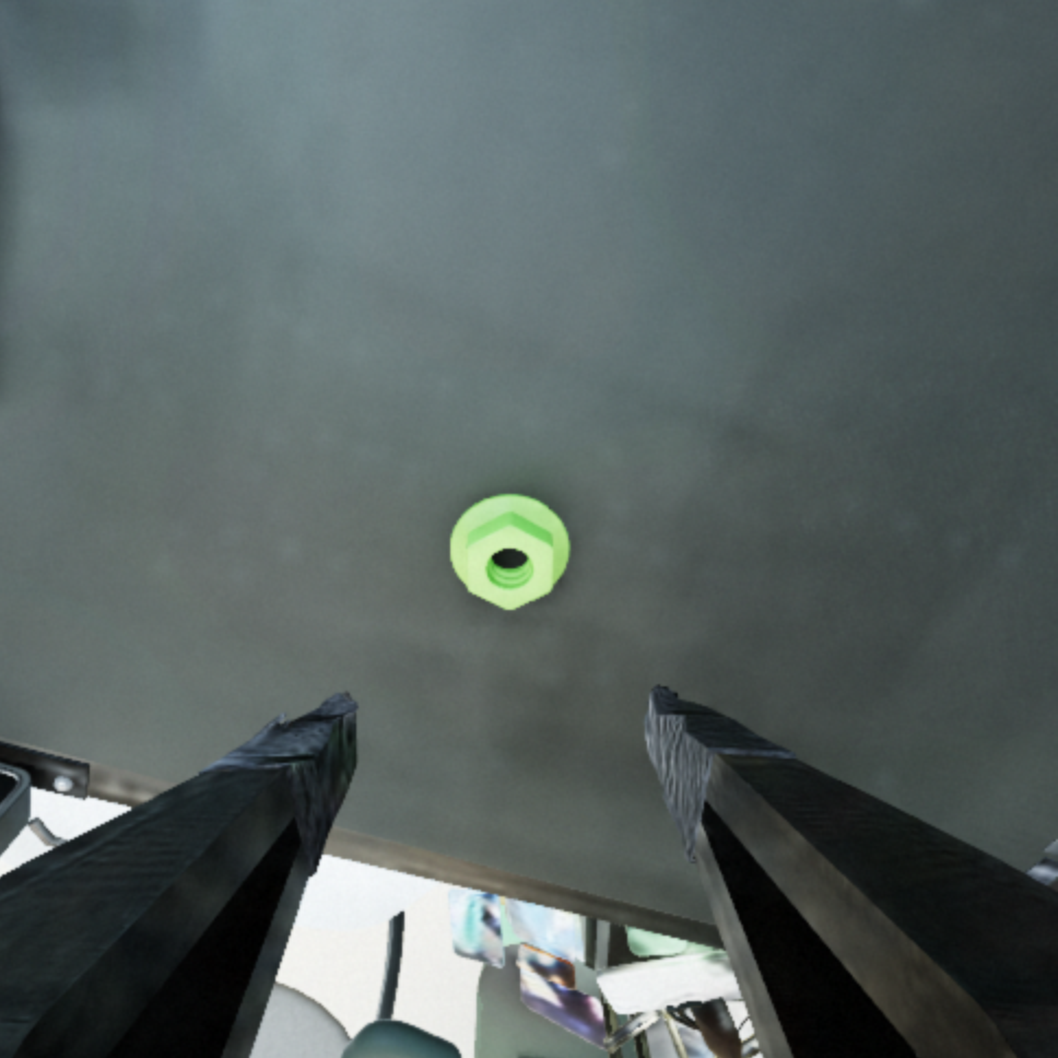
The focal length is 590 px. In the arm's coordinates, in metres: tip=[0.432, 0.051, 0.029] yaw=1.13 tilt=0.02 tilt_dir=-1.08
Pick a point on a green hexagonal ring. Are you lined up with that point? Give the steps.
Green hexagonal ring: at (508, 586)
Where the gripper would land: (504, 555)
Gap right in the picture ≈ 0.002 m
Gap up in the picture ≈ -0.004 m
Picture right, in the arm's axes = (cos(yaw), sin(yaw)) = (cos(1.13), sin(1.13)) = (0.427, 0.904)
Picture up, in the arm's axes = (-sin(yaw), cos(yaw)) = (-0.904, 0.427)
Move = gap right * picture right + gap up * picture up = 0.002 * (0.427, 0.904) + (-0.004) * (-0.904, 0.427) = (0.004, 0.000) m
New position = tip + move = (0.432, 0.051) + (0.004, 0.000) = (0.436, 0.051) m
Length of the move = sqrt(0.004^2 + 0.000^2) = 0.004 m
Lined up (within 0.02 m)? 0.004 < 0.02, so yes
